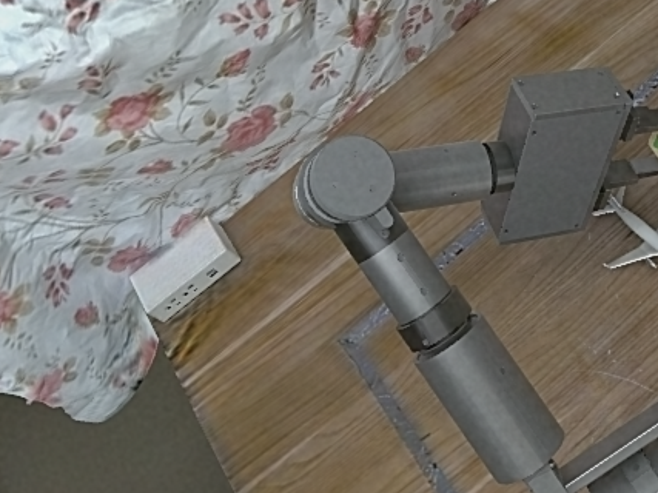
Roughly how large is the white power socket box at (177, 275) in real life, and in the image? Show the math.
Real size ≈ 14.6 cm
Opposite edges: (142, 304), (227, 235)
Apparent size = √((227 - 142)² + (304 - 235)²) = 109 px
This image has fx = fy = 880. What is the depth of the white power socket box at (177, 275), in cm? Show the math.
Distance from the camera = focal length × real size / apparent size = 880 × 14.6 / 109 = 117.9 cm
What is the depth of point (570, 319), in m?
1.060
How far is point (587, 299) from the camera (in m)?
1.065
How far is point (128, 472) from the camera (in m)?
2.107
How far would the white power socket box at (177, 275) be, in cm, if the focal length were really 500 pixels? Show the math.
Distance from the camera = focal length × real size / apparent size = 500 × 14.6 / 109 = 67.0 cm
